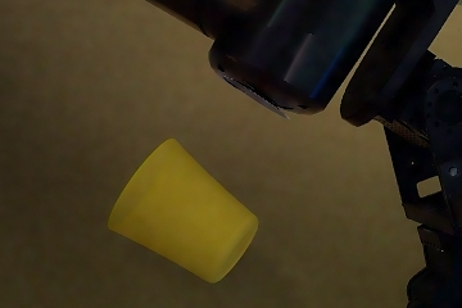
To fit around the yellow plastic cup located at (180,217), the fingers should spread 0.2 feet.
